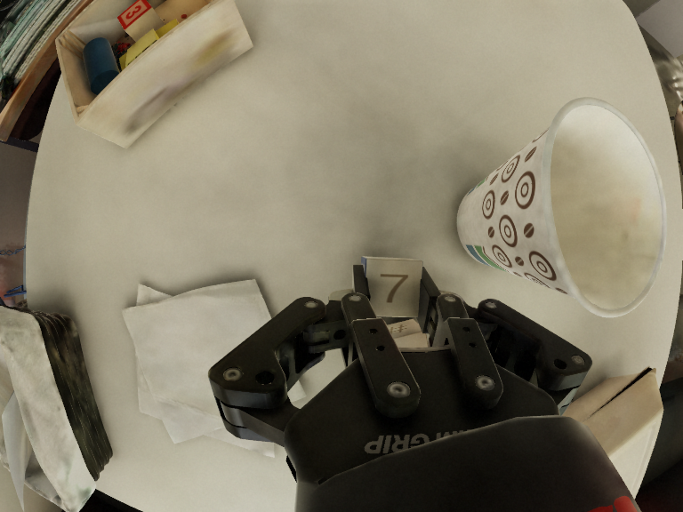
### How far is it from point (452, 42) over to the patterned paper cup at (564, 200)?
approximately 15.4 cm

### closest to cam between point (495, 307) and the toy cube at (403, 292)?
point (495, 307)

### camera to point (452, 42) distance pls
approximately 19.0 cm

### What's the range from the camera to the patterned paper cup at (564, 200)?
approximately 15.0 cm

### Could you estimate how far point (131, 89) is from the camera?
approximately 14.3 cm

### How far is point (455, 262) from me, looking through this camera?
approximately 19.4 cm

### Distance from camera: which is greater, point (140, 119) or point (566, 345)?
point (140, 119)

